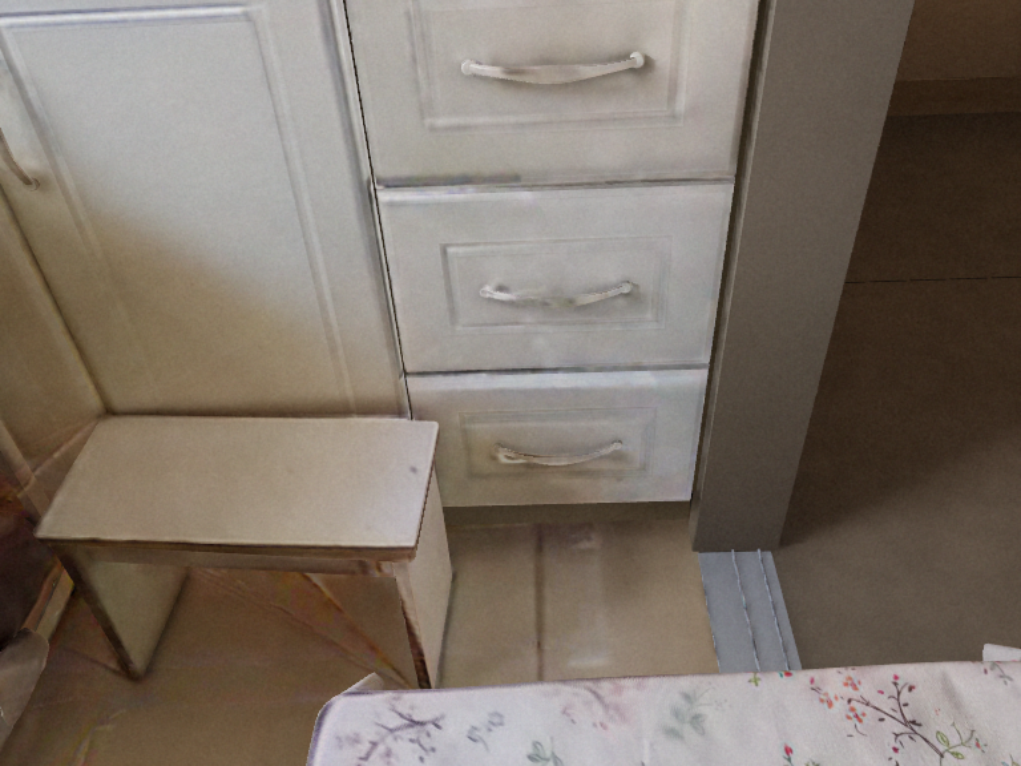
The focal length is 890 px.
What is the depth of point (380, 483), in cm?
86.8
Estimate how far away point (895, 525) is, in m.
1.128
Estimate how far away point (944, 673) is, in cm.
51.6
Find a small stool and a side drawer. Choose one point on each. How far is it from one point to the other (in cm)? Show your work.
Small stool: at (173, 504), depth ≈ 85.9 cm
Side drawer: at (644, 428), depth ≈ 97.4 cm
Offset in the image plane ≈ 47.5 cm
Depth offset = 97.4 − 85.9 = 11.5 cm
Total distance = √(offset in the image plane² + depth offset²) = √(47.5² + 11.5²) = 48.9 cm
